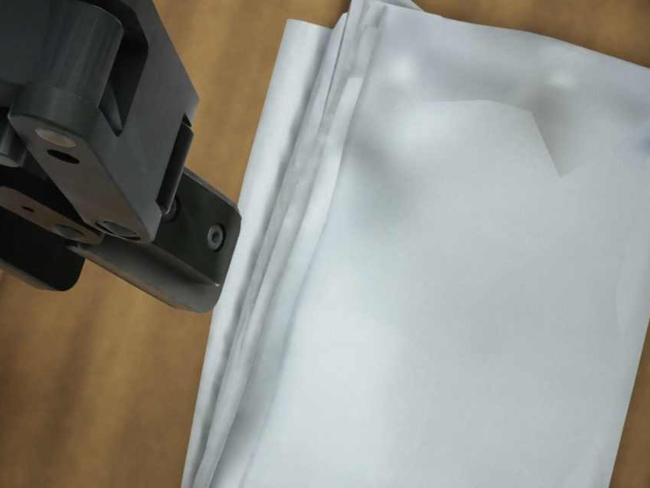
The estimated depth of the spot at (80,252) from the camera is 34.4 centimeters.
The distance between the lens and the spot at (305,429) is 42.5 centimeters.
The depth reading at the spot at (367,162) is 44.1 centimeters.
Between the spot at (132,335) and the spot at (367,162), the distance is 6.3 centimeters.
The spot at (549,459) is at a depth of 43.1 centimeters.
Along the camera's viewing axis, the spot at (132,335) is 43.9 centimeters out.
